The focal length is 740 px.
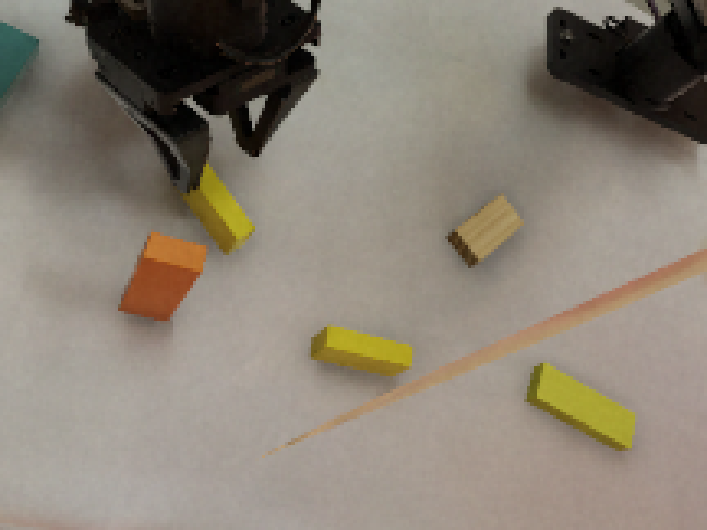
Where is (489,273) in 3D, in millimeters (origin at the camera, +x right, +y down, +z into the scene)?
(106, 6, 560)

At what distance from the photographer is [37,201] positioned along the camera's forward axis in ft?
1.465

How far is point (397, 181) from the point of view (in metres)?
0.555

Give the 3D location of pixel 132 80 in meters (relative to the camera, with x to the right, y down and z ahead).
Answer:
(-0.102, -0.087, 0.358)

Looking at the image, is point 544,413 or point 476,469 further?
point 544,413

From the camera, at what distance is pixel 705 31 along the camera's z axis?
51.2cm

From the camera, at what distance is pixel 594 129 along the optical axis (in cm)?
66.6

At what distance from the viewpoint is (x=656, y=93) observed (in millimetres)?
613

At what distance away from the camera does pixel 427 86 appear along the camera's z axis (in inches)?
23.63

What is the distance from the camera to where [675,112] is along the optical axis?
644 millimetres

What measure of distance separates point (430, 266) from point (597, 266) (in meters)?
0.163

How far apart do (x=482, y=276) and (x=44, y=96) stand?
1.048ft

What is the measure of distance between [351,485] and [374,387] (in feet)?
0.209

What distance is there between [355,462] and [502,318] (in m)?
0.161

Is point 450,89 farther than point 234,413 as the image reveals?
Yes

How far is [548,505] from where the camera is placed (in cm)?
51.0

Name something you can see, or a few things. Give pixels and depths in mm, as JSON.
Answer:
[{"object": "long yellow block", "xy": [561, 404], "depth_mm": 526}, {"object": "short yellow block", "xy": [227, 233], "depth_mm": 461}, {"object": "orange block", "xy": [165, 282], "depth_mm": 393}, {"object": "striped wooden block", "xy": [469, 237], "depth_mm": 545}]

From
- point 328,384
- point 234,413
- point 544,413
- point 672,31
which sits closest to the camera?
point 234,413
